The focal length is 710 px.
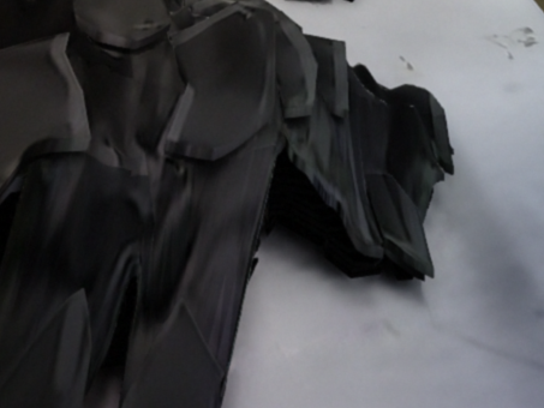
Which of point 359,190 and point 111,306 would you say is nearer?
point 111,306

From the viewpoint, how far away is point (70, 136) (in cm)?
26.8

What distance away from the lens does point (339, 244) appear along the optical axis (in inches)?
13.29

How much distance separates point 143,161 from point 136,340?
7.3 centimetres

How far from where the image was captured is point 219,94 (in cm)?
31.3

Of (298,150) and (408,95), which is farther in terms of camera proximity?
(408,95)

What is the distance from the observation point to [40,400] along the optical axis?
24.9 cm

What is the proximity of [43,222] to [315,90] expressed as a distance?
0.453 feet

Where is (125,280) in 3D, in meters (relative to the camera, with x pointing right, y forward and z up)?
(-0.055, 0.266, -0.029)

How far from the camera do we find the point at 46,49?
0.953 feet

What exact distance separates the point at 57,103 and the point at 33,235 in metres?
0.054

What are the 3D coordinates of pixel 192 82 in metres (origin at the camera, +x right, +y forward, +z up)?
(-0.035, 0.318, 0.055)

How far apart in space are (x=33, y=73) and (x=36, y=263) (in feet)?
0.256

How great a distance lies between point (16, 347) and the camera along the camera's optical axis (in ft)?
0.842

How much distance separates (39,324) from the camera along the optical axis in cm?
25.9

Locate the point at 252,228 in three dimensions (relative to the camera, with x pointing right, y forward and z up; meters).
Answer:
(-0.008, 0.299, -0.010)

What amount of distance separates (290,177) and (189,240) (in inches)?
2.31

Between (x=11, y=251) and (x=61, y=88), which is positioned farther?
(x=61, y=88)

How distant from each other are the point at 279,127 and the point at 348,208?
49 millimetres

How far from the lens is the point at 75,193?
26.8 centimetres

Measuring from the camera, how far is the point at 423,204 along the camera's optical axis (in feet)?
1.162

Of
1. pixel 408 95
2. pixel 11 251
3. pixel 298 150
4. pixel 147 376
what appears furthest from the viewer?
pixel 408 95

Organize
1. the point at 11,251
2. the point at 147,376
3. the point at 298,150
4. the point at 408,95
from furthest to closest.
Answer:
1. the point at 408,95
2. the point at 298,150
3. the point at 147,376
4. the point at 11,251
